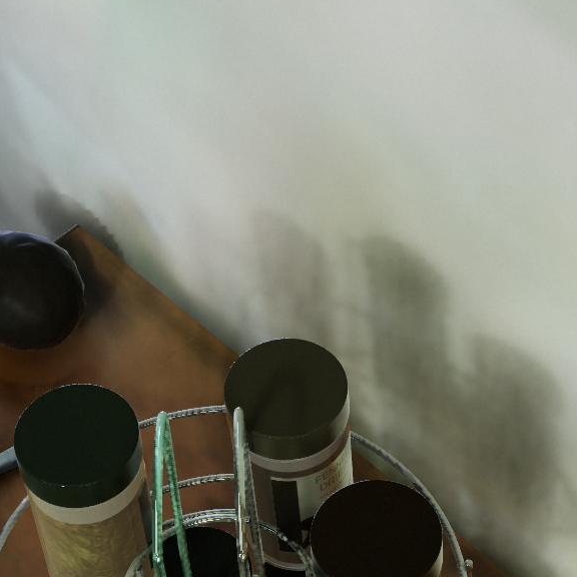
> Depth of the avocado at 37,289 from the viewer? (Unit: m) Just the number.
0.961
> pixel 17,354 vs the wire spice rack at 161,444, which is further away
pixel 17,354
> Where along the depth axis is pixel 397,190, counting from the camera? (Unit: m) Just the number.
0.761
> Verify: pixel 90,424 has smaller depth from the camera than pixel 294,97. (yes/no)
Yes
> Range to pixel 403,447? (Unit: m) Just the number.
0.905
> Compare the depth of pixel 47,252 and pixel 213,76. Which is farther?
pixel 47,252
> Find the distance between pixel 47,252 and pixel 294,97. (Unit: m) Just the number.
0.238
> Q: distance between the wire spice rack at 161,444 and the avocado at 37,289? (Unit: m) Just the number.
0.336
